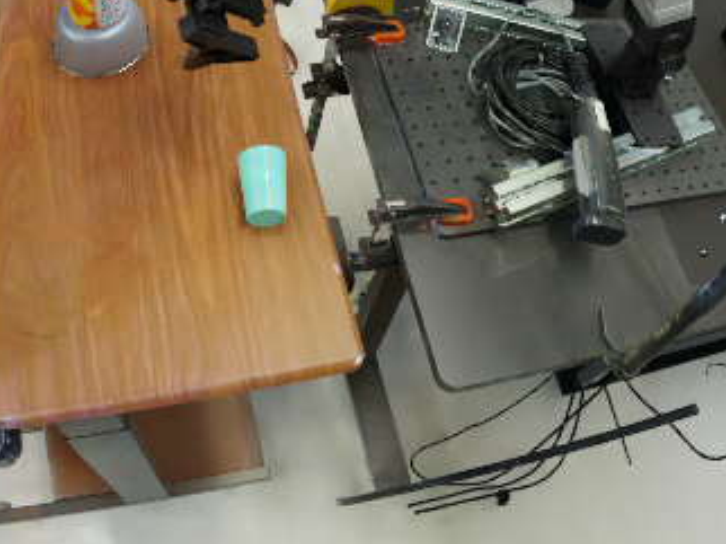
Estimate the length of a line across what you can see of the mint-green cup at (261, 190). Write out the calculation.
Actual size ~ 7.8 cm
Edge pixels: (261, 145), (261, 225)
Apparent size = 225 - 145 = 80 px
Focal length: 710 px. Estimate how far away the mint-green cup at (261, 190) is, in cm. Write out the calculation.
Distance from the camera = focal length * actual size / apparent size = 710 * 7.8 / 80 = 69.2 cm
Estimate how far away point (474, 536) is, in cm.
131.5
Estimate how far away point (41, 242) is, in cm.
62.6
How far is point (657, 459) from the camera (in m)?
1.475
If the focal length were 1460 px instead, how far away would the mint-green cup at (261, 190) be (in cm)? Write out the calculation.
Distance from the camera = focal length * actual size / apparent size = 1460 * 7.8 / 80 = 142.3 cm
